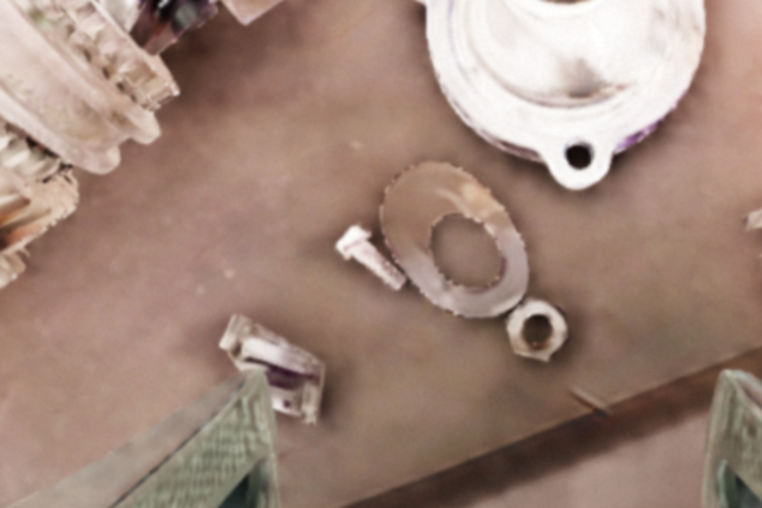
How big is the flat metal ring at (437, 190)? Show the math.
True size ≈ 5.2 cm
Edge pixels: (393, 179), (518, 304)
Size in the image = √((518 − 393)² + (304 − 179)²) = 177 px
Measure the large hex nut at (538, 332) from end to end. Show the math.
True size ≈ 1.9 cm
Edge pixels: (530, 297), (546, 360)
Size in the image = √((546 − 530)² + (360 − 297)²) = 65 px
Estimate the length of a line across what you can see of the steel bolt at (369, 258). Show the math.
True size ≈ 2.2 cm
Edge pixels: (345, 234), (398, 287)
Size in the image = √((398 − 345)² + (287 − 234)²) = 75 px
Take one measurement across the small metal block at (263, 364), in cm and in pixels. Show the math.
True size ≈ 3.3 cm
Edge pixels: (222, 340), (321, 397)
Size in the image = √((321 − 222)² + (397 − 340)²) = 114 px
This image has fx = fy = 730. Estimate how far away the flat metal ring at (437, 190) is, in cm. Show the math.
Depth = focal length × true size / size in the image = 730 × 5.2 / 177 = 21.4 cm
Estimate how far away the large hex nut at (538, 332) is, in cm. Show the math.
Depth = focal length × true size / size in the image = 730 × 1.9 / 65 = 21.3 cm
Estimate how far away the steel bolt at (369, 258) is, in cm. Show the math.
Depth = focal length × true size / size in the image = 730 × 2.2 / 75 = 21.4 cm
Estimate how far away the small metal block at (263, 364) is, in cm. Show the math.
Depth = focal length × true size / size in the image = 730 × 3.3 / 114 = 21.1 cm
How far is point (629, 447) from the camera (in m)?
0.21
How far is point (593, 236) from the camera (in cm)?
21.9
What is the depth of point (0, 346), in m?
0.22
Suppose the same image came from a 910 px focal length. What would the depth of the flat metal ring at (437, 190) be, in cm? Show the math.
Depth = focal length × true size / size in the image = 910 × 5.2 / 177 = 26.7 cm
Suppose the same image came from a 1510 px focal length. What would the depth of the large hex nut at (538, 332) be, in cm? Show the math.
Depth = focal length × true size / size in the image = 1510 × 1.9 / 65 = 44.1 cm
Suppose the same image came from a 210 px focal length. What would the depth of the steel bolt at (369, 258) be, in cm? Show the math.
Depth = focal length × true size / size in the image = 210 × 2.2 / 75 = 6.2 cm
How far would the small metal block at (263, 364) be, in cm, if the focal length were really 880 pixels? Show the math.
Depth = focal length × true size / size in the image = 880 × 3.3 / 114 = 25.5 cm
